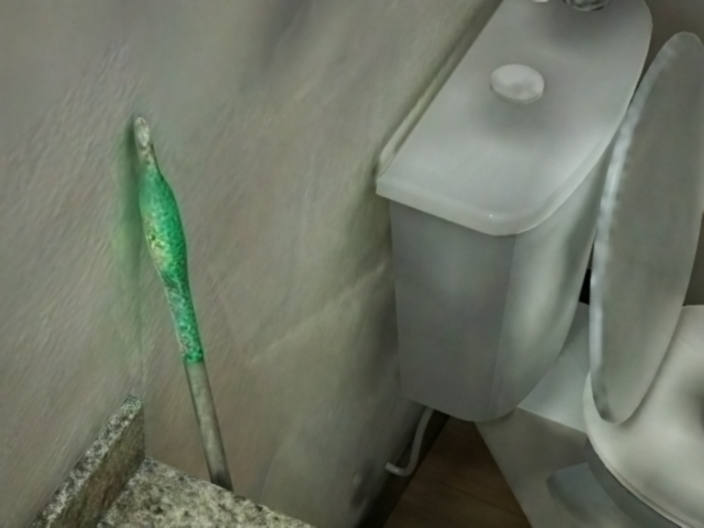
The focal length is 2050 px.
The toilet lid at (633, 260) sits 226 cm from the camera.
The actual distance between the mop at (162, 215) and the toilet lid at (633, 260) is close to 80 cm.
Of the surface at (593, 301) and the mop at (162, 215), the one in front from the camera's view is the mop at (162, 215).
The z-distance from the camera to the surface at (654, 371) is 248 cm.
Going straight from the surface at (45, 215) to the surface at (426, 435) covers 146 cm.
